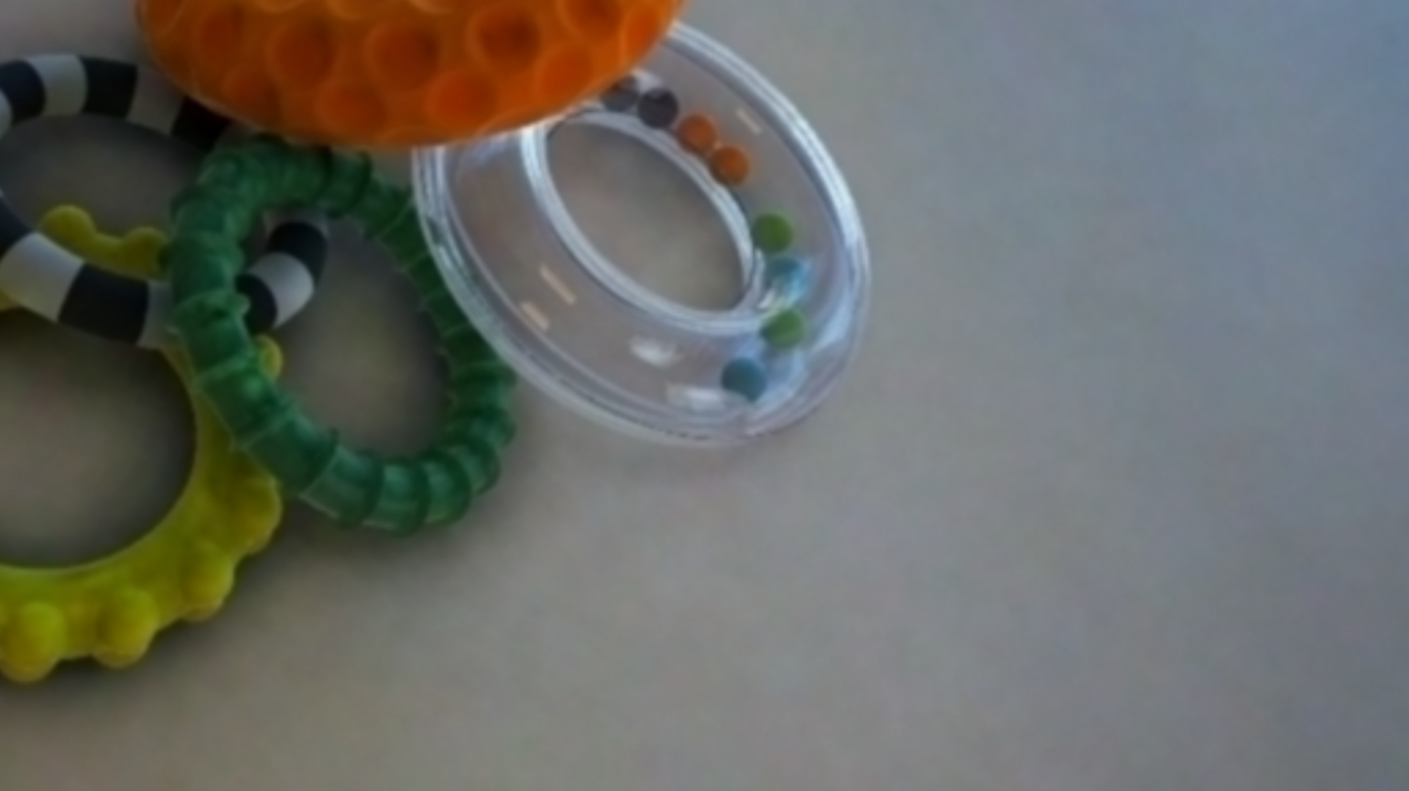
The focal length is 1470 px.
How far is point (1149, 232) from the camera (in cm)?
30.8
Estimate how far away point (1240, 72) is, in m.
0.35
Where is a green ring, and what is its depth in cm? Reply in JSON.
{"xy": [218, 339], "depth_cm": 18.9}
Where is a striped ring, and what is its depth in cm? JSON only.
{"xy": [42, 86], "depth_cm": 22.1}
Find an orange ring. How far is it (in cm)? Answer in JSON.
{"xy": [569, 20], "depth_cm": 20.6}
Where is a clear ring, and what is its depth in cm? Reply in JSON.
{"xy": [468, 199], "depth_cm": 21.6}
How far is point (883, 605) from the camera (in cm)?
24.0
